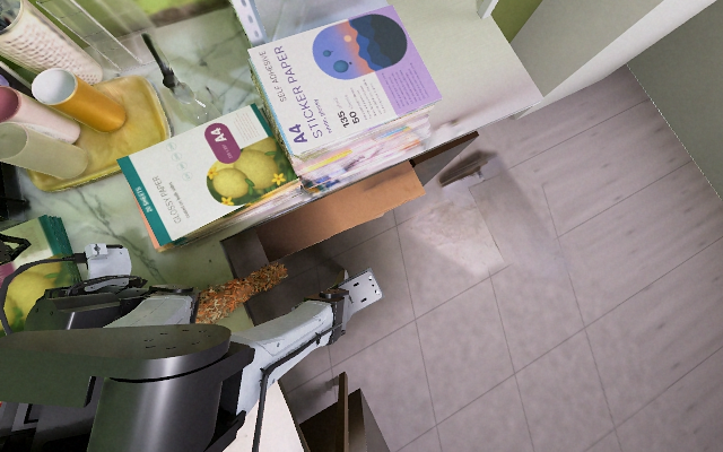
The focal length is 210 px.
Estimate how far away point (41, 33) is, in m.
0.429
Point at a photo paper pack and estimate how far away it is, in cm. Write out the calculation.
Position in the image: (199, 164)
Edge pixels: (187, 130), (228, 212)
Apparent size = sqrt((228 - 187)**2 + (212 - 130)**2) = 92 px
Real size ~ 21.9 cm
Depth = focal length * real size / apparent size = 210 * 21.9 / 92 = 50.0 cm
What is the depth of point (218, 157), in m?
0.488
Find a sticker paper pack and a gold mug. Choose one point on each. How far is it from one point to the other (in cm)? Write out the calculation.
Sticker paper pack: at (376, 147), depth ~ 46.7 cm
Gold mug: at (69, 89), depth ~ 47.8 cm
Offset in the image plane ~ 70.4 cm
Depth offset = 47.8 - 46.7 = 1.1 cm
Straight-line distance = sqrt(offset in the image plane**2 + depth offset**2) = sqrt(70.4**2 + 1.1**2) = 70.4 cm
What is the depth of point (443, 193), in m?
1.519
